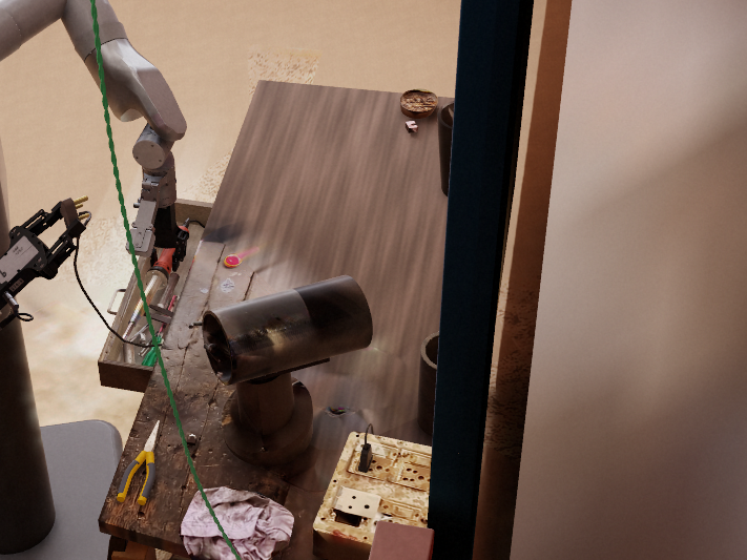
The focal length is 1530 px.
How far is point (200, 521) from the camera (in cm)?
223.8
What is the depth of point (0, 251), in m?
2.344
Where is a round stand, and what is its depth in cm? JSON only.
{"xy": [256, 434], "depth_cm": 233.8}
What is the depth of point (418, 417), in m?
2.374
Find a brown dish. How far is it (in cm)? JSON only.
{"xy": [416, 100], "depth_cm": 300.2}
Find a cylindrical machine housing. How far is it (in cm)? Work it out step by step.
Location: (296, 334)
Opposite edges: (205, 351), (368, 306)
Apparent size = √((368 - 205)² + (351 - 306)²) = 169 px
Actual size ≈ 25.0 cm
Distance = focal length × actual size / apparent size = 1530 × 25.0 / 169 = 226.3 cm
